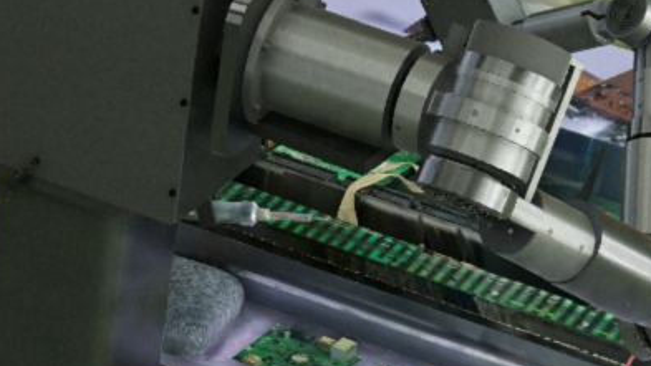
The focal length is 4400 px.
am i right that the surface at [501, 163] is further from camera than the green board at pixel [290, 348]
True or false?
False.
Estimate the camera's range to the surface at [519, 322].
Roughly 4.53 m.
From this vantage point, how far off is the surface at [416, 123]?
Roughly 3.93 m.
